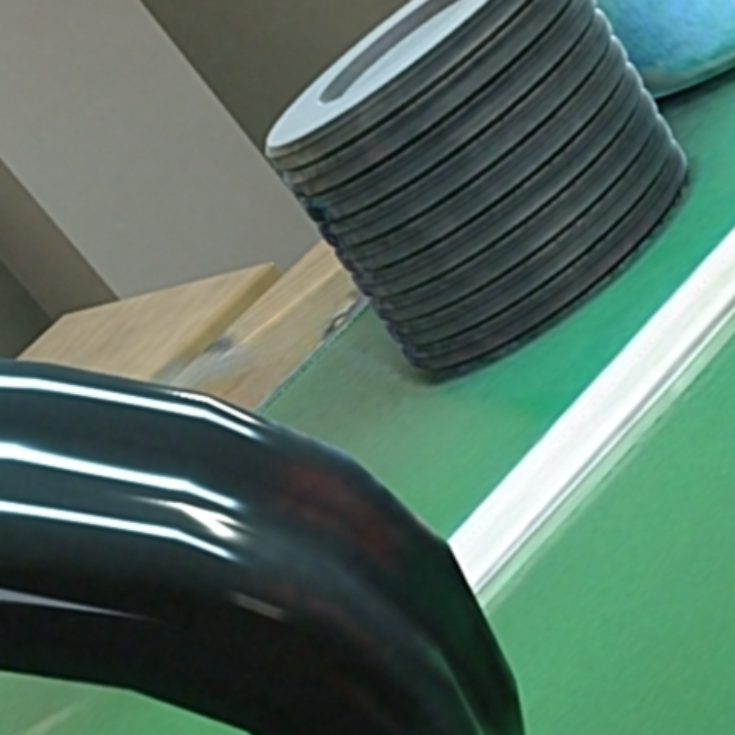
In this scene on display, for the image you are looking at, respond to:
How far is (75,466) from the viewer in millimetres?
81

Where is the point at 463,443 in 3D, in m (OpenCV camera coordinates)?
(0.038, 0.030, 0.717)

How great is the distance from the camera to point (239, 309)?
1.707 m

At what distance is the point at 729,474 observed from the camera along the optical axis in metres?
0.548

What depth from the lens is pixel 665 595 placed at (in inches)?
20.21

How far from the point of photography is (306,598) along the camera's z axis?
0.078m

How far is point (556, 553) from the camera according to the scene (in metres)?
0.581

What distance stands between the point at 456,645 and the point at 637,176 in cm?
69.4

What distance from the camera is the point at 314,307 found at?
4.962ft

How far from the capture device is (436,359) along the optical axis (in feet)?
2.626

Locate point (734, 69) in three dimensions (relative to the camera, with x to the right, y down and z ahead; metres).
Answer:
(0.178, -0.144, 0.893)

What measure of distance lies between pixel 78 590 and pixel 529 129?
2.212ft

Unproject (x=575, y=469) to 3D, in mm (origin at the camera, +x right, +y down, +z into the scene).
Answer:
(69, 34, 609)

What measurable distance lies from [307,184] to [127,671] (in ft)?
2.291

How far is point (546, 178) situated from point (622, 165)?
0.125ft

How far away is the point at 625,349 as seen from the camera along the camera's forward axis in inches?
26.33
